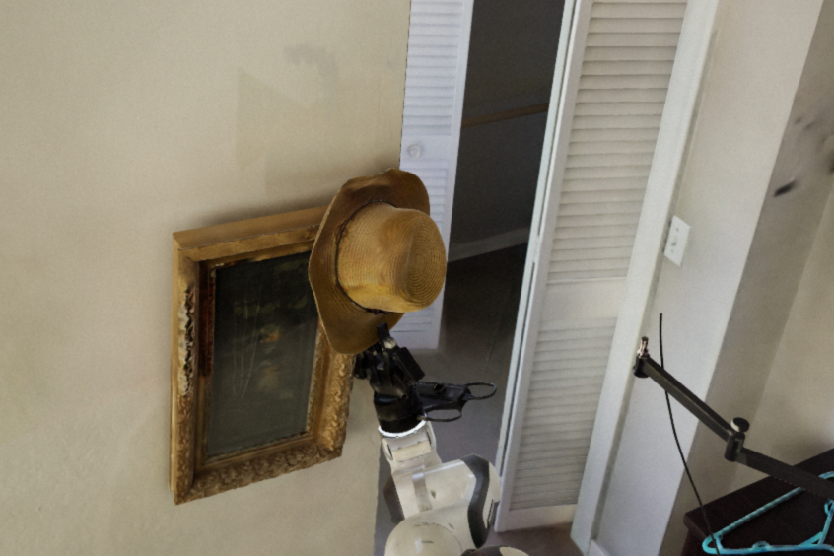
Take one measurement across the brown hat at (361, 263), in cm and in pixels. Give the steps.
Real size: about 21.3 cm
Edge pixels: (309, 280), (441, 238)
Apparent size = sqrt((441 - 309)^2 + (280 - 238)^2) = 139 px
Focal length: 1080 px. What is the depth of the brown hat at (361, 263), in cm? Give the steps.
Distance from the camera = focal length * real size / apparent size = 1080 * 21.3 / 139 = 165.5 cm
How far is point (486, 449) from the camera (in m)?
3.499
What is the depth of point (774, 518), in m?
2.277
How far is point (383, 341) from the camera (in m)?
1.725
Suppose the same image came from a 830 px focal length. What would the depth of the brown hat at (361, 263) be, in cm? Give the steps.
Distance from the camera = focal length * real size / apparent size = 830 * 21.3 / 139 = 127.2 cm
